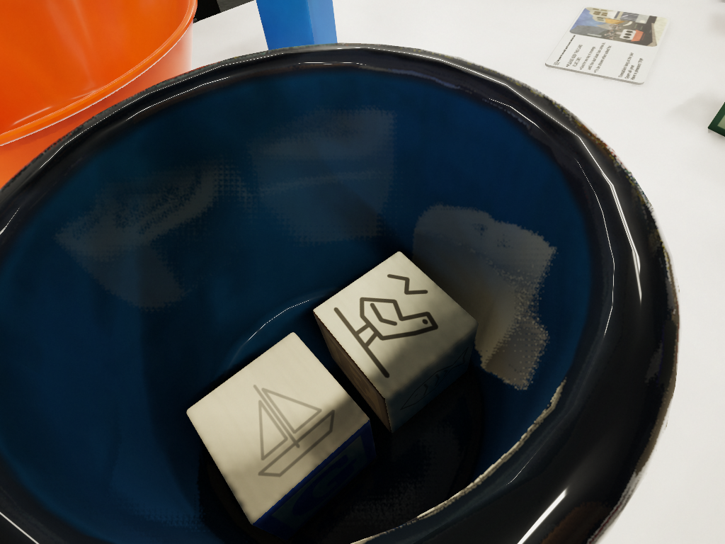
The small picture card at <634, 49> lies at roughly twenty-five centimetres from the camera.
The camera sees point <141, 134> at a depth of eight centimetres.
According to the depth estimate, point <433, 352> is ten centimetres from the camera.
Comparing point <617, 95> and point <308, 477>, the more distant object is point <617, 95>.
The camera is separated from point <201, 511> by nine centimetres.
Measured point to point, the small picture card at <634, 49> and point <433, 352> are twenty-six centimetres apart.
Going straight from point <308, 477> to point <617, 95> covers twenty-five centimetres.
